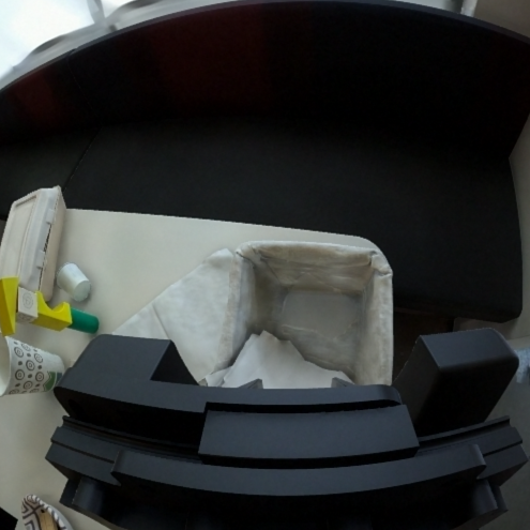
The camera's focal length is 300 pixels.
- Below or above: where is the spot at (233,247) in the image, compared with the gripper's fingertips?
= above
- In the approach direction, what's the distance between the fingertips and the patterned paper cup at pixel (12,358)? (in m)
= 0.052
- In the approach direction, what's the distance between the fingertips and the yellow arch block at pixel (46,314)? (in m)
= 0.095
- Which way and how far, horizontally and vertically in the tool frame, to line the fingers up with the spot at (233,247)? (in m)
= 0.079 left / 0.021 down
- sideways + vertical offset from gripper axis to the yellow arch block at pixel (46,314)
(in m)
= 0.291 left / 0.036 down
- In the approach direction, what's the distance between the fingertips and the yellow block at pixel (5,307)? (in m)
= 0.051
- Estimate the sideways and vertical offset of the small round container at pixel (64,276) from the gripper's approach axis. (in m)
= 0.341 left / 0.041 down
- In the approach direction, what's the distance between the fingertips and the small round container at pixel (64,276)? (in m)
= 0.193
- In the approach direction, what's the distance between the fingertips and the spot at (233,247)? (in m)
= 0.236
